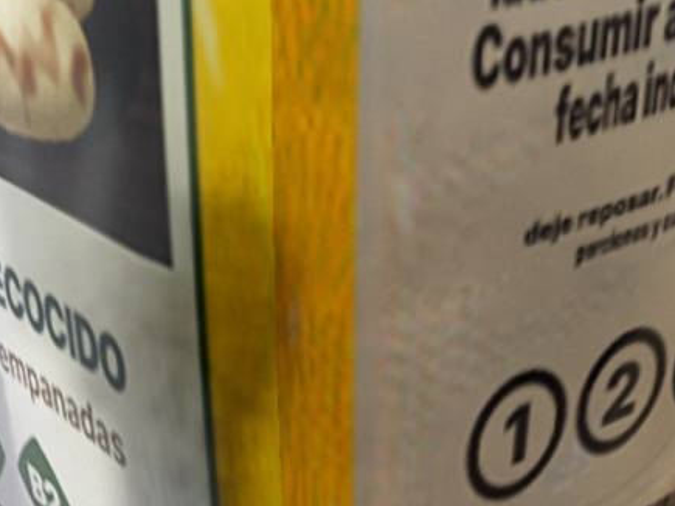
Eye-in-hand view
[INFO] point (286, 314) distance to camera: 9.0 cm.
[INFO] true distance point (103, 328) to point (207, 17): 3.5 cm.
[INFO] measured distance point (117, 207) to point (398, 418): 2.9 cm.
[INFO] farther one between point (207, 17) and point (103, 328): Point (103, 328).
